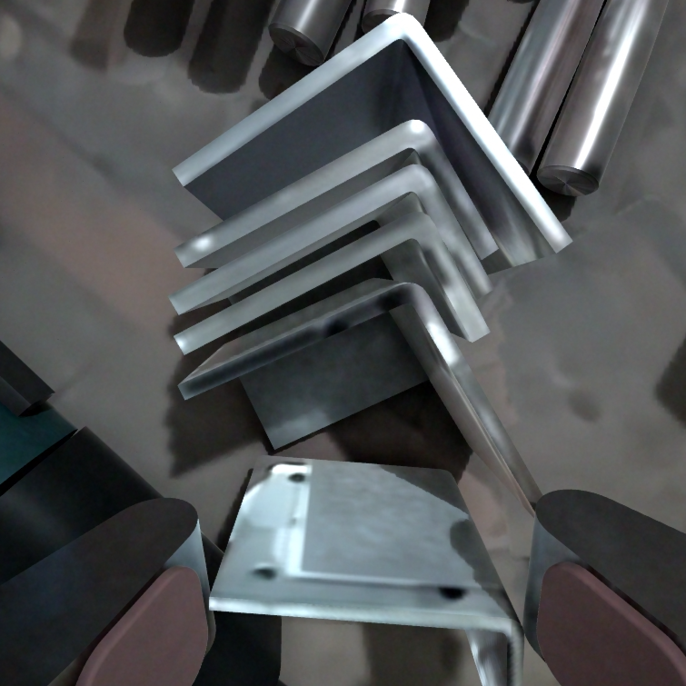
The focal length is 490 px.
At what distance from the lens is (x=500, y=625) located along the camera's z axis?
0.111 meters

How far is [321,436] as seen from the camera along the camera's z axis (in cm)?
19.3

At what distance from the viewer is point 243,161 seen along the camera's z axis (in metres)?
0.127

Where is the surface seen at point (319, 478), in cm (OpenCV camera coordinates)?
(-0.8, 4.6, 16.4)

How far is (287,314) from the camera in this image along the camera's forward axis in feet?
0.590

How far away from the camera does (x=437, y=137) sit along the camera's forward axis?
13.6cm

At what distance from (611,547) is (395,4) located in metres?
0.173

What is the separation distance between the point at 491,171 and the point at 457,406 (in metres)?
0.070

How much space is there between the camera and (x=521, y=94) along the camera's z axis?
0.544ft

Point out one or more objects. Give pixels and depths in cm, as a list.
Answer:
- steel angle bracket (322, 543): 13.0 cm

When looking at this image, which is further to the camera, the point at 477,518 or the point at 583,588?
the point at 477,518

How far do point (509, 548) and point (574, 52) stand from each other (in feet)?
0.606

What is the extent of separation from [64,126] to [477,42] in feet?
0.533

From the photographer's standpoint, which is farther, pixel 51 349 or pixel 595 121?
pixel 51 349

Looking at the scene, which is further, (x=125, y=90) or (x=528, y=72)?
(x=125, y=90)

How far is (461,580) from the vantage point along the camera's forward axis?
4.77 inches

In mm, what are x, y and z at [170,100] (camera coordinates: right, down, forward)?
(-67, -94, 188)

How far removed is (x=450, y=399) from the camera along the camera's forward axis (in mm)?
159
